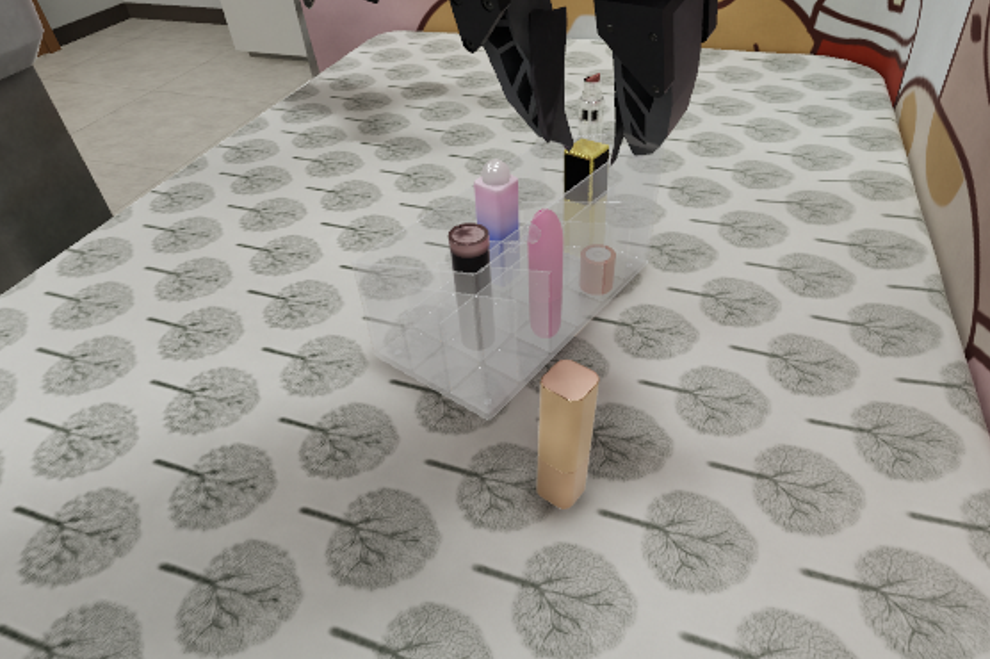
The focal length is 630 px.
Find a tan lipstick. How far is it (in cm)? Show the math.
Pixel: (563, 485)
Edges: (536, 482), (585, 482)
Size in the image = 585 - 536 = 49 px
Actual size ≈ 2.3 cm
Depth = focal length × actual size / size in the image = 630 × 2.3 / 49 = 29.6 cm
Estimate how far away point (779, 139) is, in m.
0.57
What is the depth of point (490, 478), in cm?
30.6
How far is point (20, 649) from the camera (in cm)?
25.2
